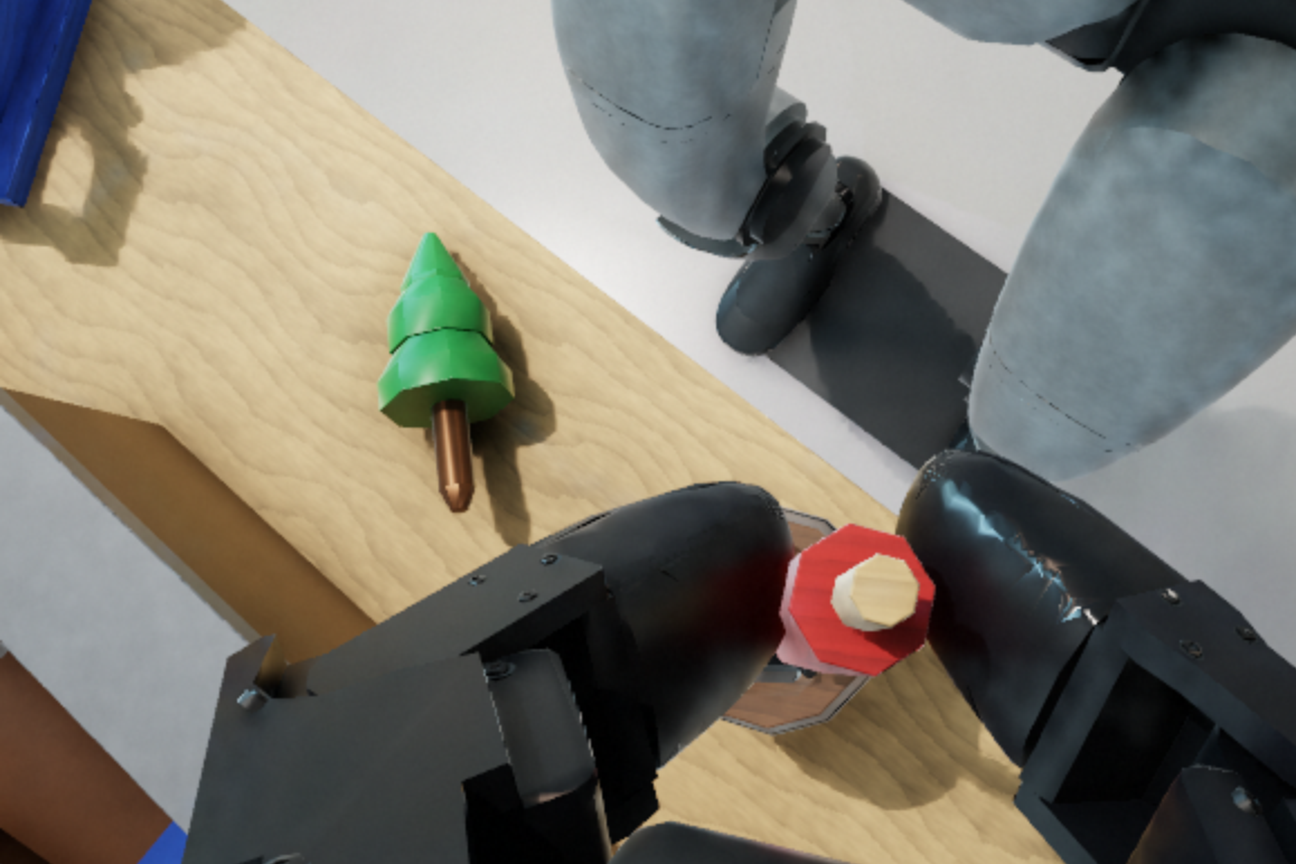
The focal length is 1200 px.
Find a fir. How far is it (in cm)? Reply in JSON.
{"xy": [442, 310], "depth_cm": 27.0}
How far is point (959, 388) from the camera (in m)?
1.033
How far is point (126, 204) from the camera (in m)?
0.310
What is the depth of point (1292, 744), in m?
0.096
